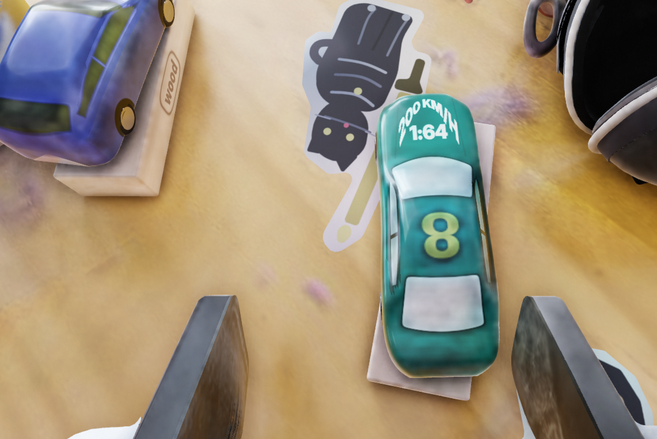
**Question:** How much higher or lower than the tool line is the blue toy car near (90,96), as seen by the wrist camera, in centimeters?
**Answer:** Up 4 cm.

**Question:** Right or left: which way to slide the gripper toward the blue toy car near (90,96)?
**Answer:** Left.

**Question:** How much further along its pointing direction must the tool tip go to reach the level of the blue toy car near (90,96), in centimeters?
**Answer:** 4 cm.

